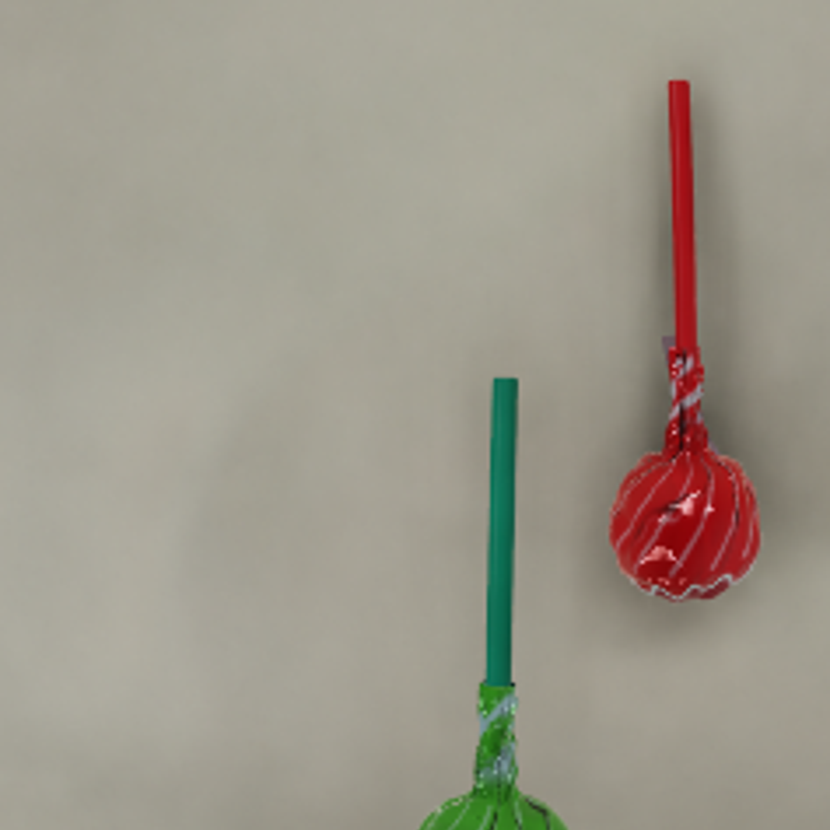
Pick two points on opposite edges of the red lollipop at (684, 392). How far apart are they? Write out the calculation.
True span: about 8.7 cm
Edges: (684, 81), (684, 601)
Apparent span = 601 - 81 = 520 px
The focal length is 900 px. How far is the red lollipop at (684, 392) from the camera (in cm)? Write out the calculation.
Depth = focal length * true span / apparent span = 900 * 8.7 / 520 = 15.1 cm
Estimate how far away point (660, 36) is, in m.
0.149
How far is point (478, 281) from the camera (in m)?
0.159
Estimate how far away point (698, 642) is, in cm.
17.4
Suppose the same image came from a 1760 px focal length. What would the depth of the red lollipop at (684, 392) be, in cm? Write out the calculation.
Depth = focal length * true span / apparent span = 1760 * 8.7 / 520 = 29.4 cm
